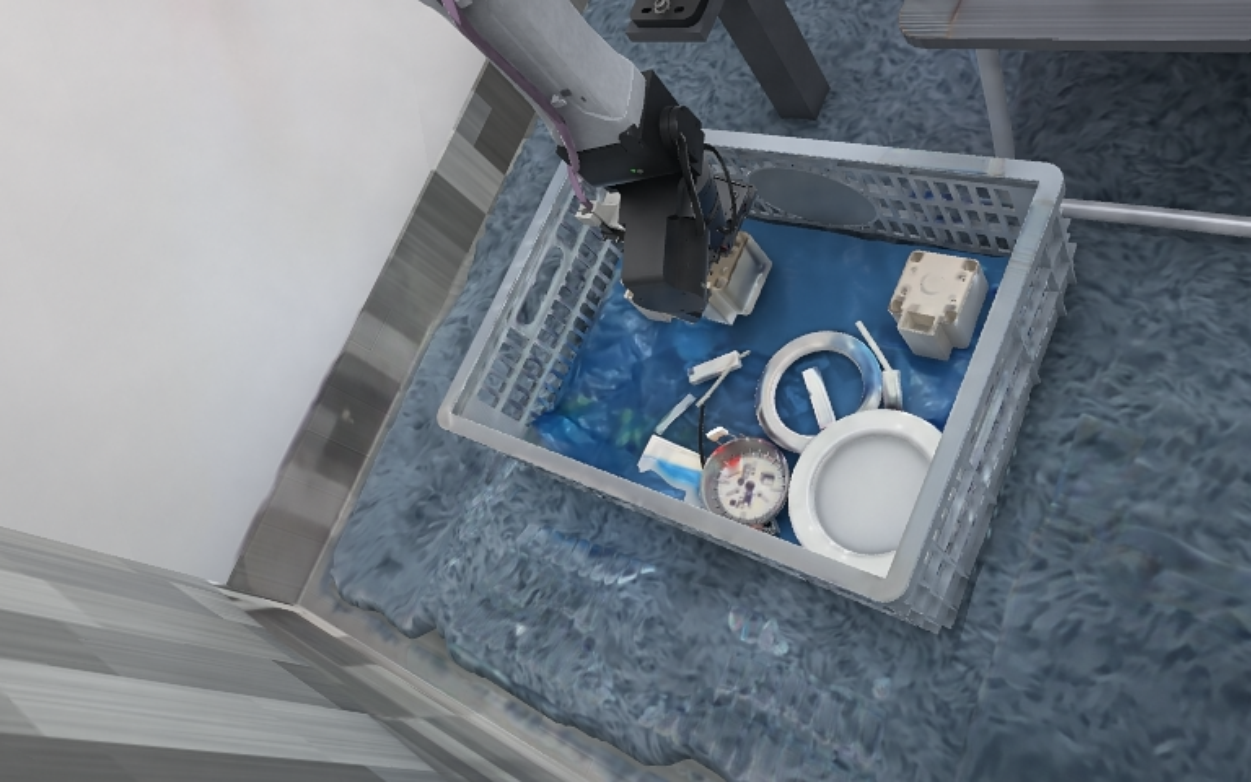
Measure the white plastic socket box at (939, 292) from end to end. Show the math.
True size ≈ 9.2 cm
Endpoints: (918, 355), (952, 255)
Size in pixels = √((952 − 918)² + (355 − 255)²) = 106 px
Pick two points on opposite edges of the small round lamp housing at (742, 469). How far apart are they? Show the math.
True size ≈ 8.1 cm
Endpoints: (702, 469), (787, 469)
Size in pixels = 787 − 702 = 85 px
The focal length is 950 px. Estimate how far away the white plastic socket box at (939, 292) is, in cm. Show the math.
Depth = focal length × true size ÷ size in pixels = 950 × 9.2 ÷ 106 = 82.5 cm
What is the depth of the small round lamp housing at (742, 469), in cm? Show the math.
Depth = focal length × true size ÷ size in pixels = 950 × 8.1 ÷ 85 = 90.5 cm
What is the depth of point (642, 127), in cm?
64.3
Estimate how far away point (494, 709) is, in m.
0.952
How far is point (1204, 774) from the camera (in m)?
0.631
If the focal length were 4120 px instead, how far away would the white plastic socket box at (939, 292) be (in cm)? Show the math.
Depth = focal length × true size ÷ size in pixels = 4120 × 9.2 ÷ 106 = 357.6 cm
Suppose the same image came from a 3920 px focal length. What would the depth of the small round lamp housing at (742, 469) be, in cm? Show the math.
Depth = focal length × true size ÷ size in pixels = 3920 × 8.1 ÷ 85 = 373.6 cm
